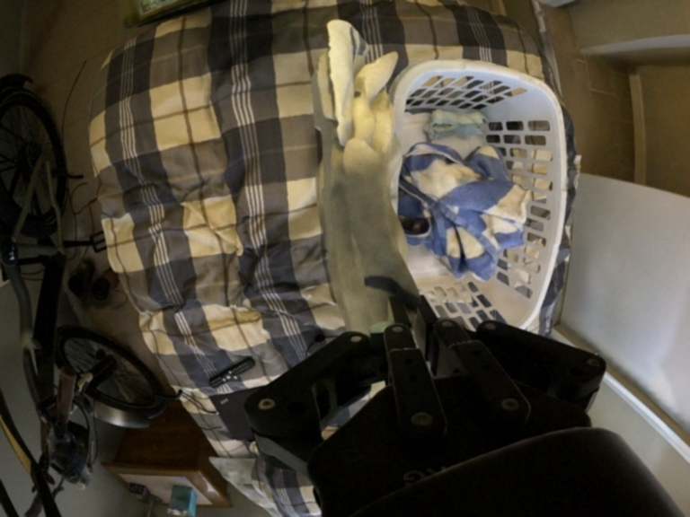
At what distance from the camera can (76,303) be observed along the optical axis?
124.3 centimetres

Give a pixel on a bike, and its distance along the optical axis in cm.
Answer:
[76, 463], 51.0 cm

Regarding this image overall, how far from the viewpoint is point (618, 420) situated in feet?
2.957

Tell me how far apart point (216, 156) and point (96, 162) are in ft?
1.136

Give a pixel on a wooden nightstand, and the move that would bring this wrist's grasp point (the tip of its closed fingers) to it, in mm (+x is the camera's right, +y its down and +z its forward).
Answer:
(145, 453), offset (-1110, 1021, 956)

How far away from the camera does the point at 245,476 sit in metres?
0.954

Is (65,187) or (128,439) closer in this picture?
(65,187)

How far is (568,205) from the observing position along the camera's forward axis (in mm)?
792

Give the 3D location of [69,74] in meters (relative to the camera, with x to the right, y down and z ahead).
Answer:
(-1.438, -0.960, 0.880)

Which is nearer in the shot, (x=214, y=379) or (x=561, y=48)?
(x=214, y=379)

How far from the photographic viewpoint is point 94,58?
0.895 meters

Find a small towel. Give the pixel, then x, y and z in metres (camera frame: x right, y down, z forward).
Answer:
(449, 127), at (0.243, -0.306, 0.624)

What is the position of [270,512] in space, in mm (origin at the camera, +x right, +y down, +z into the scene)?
(-350, 1197, 1034)

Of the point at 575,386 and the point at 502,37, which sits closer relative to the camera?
the point at 575,386

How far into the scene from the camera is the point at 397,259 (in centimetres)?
16.1

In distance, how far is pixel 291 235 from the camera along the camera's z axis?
68.4cm

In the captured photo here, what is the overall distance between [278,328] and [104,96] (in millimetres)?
779

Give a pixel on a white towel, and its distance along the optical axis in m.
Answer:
(349, 104), 0.166 m

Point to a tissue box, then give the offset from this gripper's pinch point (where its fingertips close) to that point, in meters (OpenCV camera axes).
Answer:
(181, 497), offset (-0.844, 1.152, 0.826)

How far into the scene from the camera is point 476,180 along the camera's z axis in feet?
1.823

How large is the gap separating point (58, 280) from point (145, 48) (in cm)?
99.2

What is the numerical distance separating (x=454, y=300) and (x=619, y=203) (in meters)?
0.975

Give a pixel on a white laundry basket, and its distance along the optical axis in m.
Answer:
(497, 291), 0.734 m
